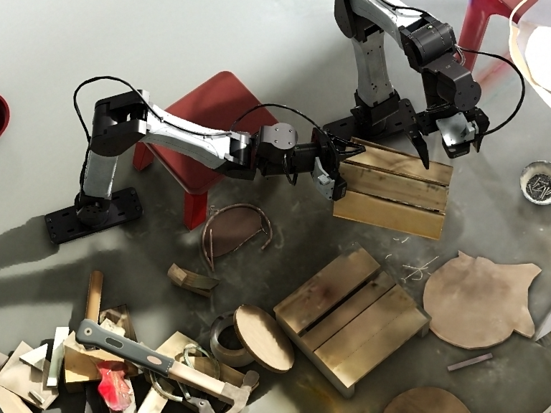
Relative to the camera, the hammer located at column 130, row 351 sits at a depth of 2.80 m.
Relative to the camera, the wooden disc located at column 265, row 339 sits at a depth of 2.84 m.
Relative to the camera, the wood offcut located at column 24, row 373 sits at a depth of 2.87 m.
Relative to the camera, the slatted wooden container located at column 381, row 162 sits at a depth of 2.82 m.
Relative to the camera, the flat tan board located at column 497, row 294 sits at a depth of 2.93 m.
Relative to the camera, the spot at column 71, row 392 sits at a depth of 2.88 m.
In camera coordinates, the wooden crate located at column 383, row 330 has a depth of 2.83 m.
